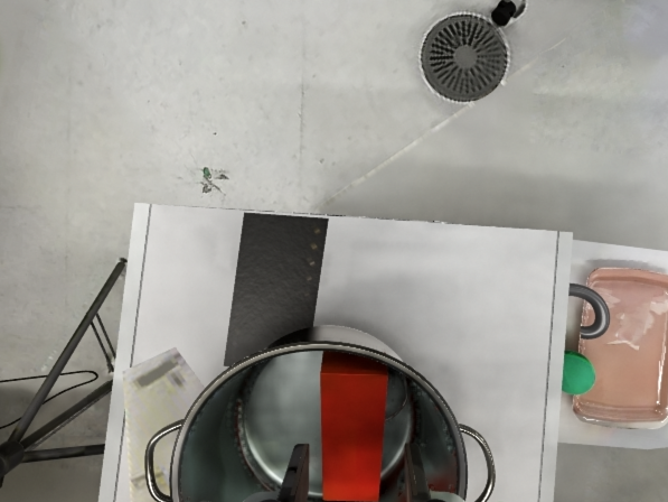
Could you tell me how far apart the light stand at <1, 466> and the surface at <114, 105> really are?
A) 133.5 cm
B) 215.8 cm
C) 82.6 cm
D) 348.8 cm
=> C)
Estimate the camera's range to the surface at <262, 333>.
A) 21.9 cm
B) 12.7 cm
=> A)
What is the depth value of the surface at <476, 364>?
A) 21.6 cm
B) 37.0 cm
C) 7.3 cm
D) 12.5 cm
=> A)
